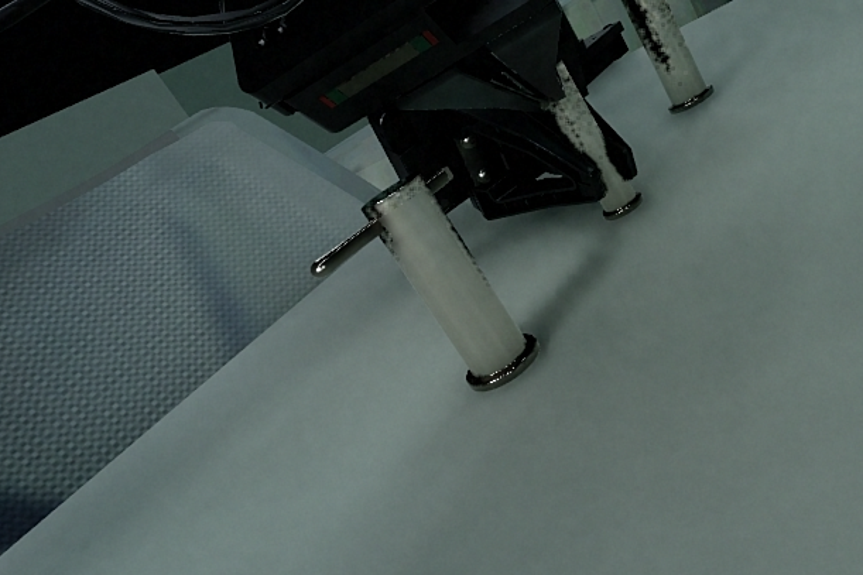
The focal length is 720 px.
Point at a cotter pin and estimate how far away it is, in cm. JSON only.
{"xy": [376, 229], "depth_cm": 20.0}
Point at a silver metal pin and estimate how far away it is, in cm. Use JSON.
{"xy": [480, 311], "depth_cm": 21.0}
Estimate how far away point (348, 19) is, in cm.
16.7
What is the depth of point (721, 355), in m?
0.166
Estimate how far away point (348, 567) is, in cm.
17.5
